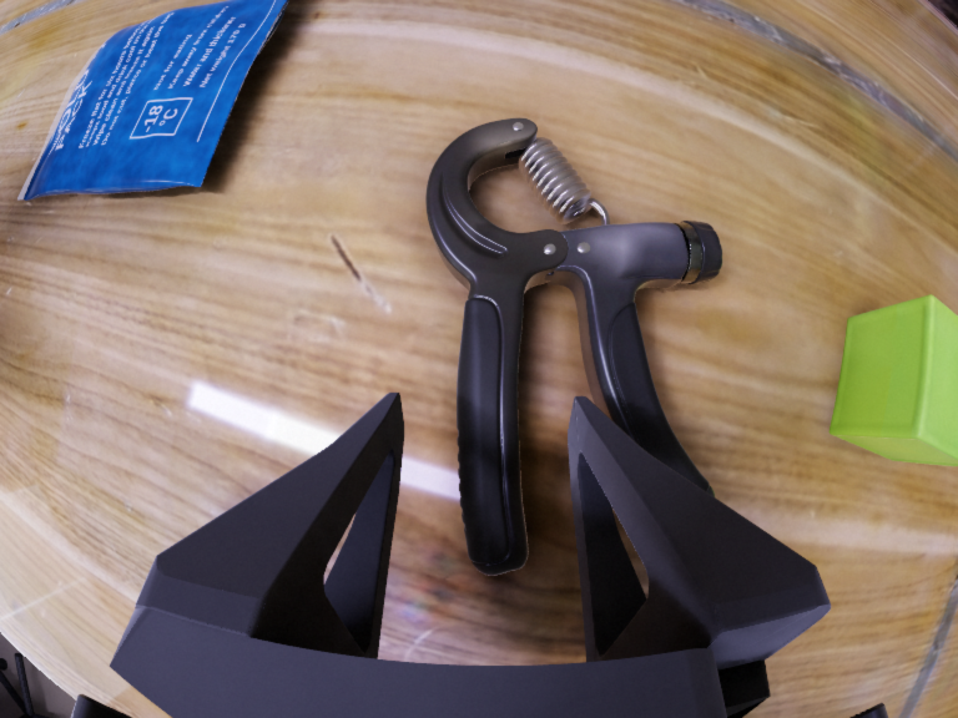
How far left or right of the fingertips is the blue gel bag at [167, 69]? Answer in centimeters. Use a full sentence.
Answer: Measured left/right from the fingertips, the blue gel bag at [167, 69] sits 15.4 cm left.
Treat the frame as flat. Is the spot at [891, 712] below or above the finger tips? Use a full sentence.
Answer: In the frame, the spot at [891, 712] is below the finger tips.
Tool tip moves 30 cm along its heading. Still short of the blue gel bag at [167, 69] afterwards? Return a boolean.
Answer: false
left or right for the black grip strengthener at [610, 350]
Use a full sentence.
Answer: With the gripper as reference, the black grip strengthener at [610, 350] sits to the right.
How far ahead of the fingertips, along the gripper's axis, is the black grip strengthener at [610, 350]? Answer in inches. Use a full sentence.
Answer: The fingertips would draw even with the black grip strengthener at [610, 350] after a forward move of 0.9 in.
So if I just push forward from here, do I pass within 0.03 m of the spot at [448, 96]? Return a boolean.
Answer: false
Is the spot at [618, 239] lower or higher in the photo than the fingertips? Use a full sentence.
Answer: In the photo, the spot at [618, 239] appears higher than the fingertips.
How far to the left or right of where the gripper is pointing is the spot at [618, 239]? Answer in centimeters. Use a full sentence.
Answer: The lateral shift required before the jaws line up with the spot at [618, 239] is 4.2 cm right.
